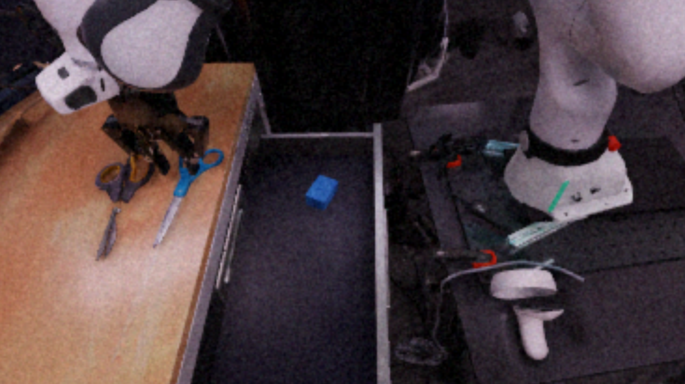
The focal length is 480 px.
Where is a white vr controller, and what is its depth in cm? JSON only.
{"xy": [512, 282], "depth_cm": 68.2}
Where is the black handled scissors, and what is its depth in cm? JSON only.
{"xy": [114, 192], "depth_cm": 71.3}
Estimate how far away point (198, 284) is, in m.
0.639
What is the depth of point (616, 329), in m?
0.725
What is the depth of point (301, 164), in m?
1.051
